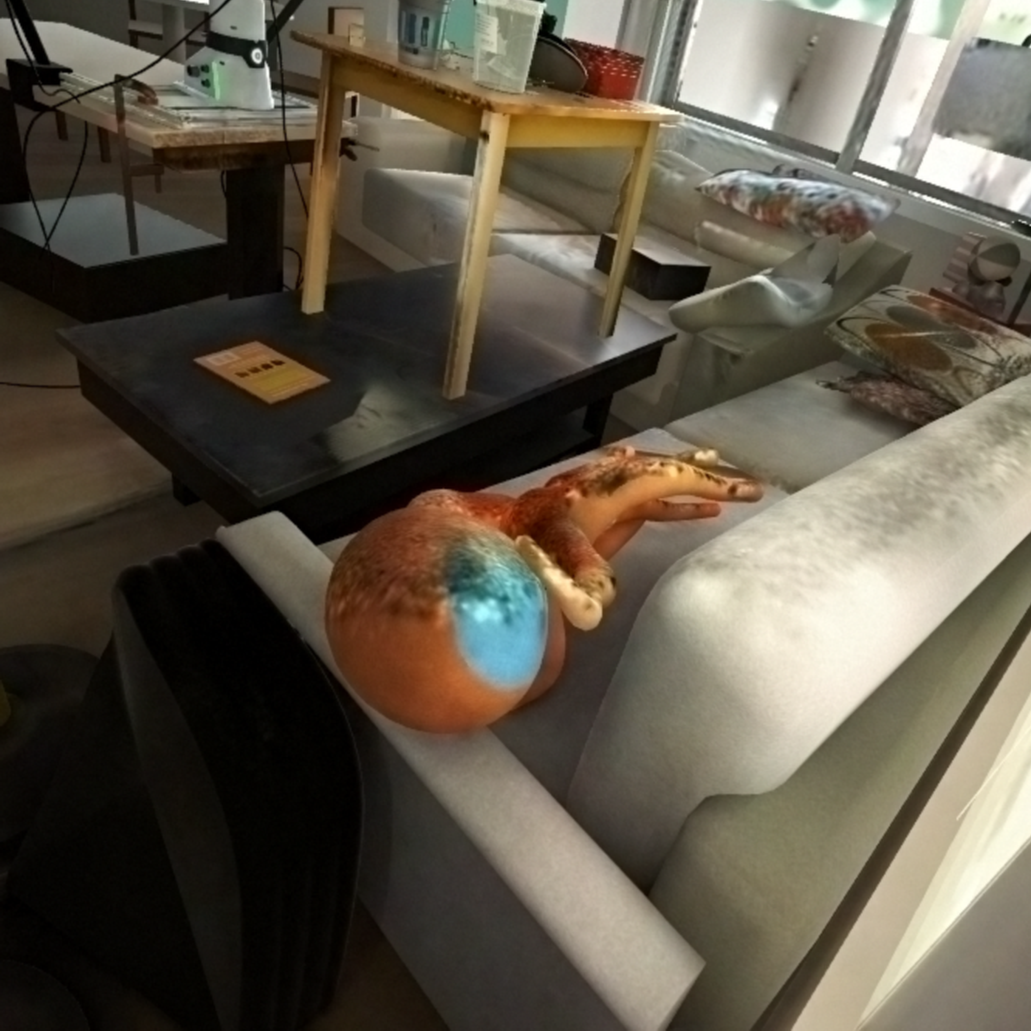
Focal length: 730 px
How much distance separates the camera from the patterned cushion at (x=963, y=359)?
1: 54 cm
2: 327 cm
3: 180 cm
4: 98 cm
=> 3
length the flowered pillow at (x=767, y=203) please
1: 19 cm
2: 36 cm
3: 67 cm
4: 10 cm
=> 3
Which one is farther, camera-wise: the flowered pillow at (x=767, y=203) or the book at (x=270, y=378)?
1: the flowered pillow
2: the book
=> 1
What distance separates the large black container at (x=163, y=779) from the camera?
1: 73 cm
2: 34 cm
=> 1
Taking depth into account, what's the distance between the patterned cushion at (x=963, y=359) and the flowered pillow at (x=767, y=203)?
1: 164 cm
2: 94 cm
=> 2
